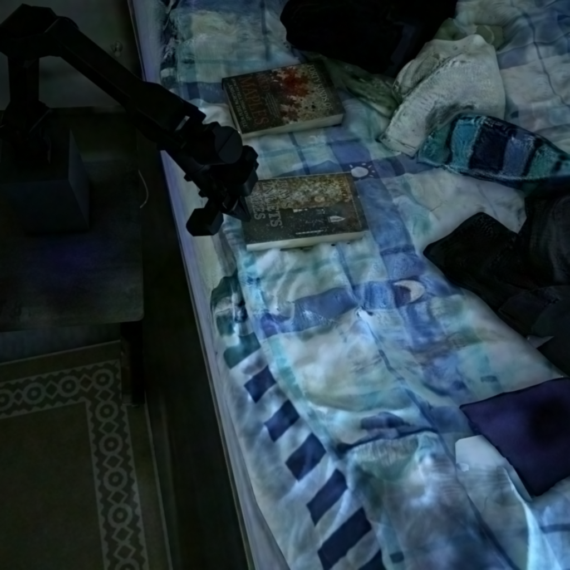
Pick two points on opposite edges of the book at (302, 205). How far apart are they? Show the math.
Actual span ~ 15.6 cm
Endpoints: (300, 175), (307, 249)
Span in pixels = sqrt((307 - 300)**2 + (249 - 175)**2) = 74 px
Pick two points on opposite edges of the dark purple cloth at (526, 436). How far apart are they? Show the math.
Actual span ~ 17.3 cm
Endpoints: (514, 391), (542, 494)
Span in pixels = sqrt((542 - 514)**2 + (494 - 391)**2) = 107 px
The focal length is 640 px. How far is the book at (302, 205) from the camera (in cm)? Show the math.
Distance = focal length * actual span / span in pixels = 640 * 15.6 / 74 = 134.9 cm
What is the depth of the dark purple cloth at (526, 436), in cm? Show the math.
Distance = focal length * actual span / span in pixels = 640 * 17.3 / 107 = 103.5 cm
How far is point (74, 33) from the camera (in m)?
0.952
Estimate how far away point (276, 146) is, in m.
1.393
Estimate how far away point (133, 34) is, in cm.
227.1
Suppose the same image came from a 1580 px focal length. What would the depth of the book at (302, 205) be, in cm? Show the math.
Distance = focal length * actual span / span in pixels = 1580 * 15.6 / 74 = 333.1 cm
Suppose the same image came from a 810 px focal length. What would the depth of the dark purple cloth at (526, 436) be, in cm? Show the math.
Distance = focal length * actual span / span in pixels = 810 * 17.3 / 107 = 131.0 cm
